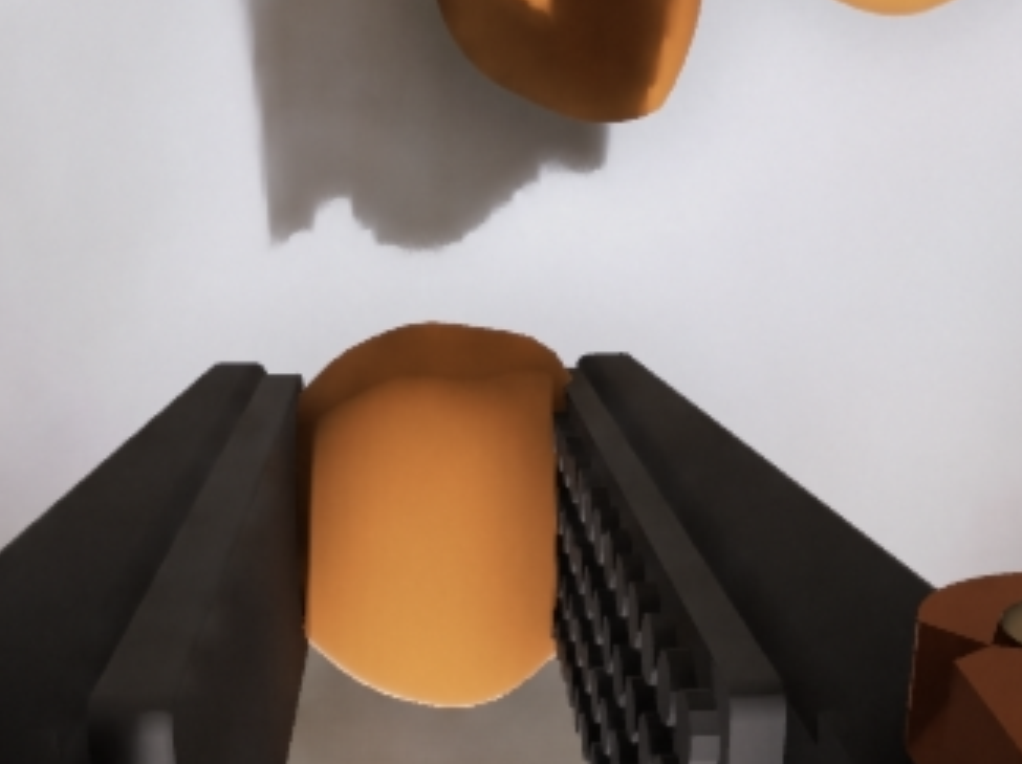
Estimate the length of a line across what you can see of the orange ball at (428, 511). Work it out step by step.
Real size ≈ 2.9 cm
Edge pixels: (420, 703), (437, 321)
Apparent size = √((437 − 420)² + (703 − 321)²) = 382 px
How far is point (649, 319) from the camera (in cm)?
14.7
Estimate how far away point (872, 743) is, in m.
0.04
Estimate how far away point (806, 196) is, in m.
0.14
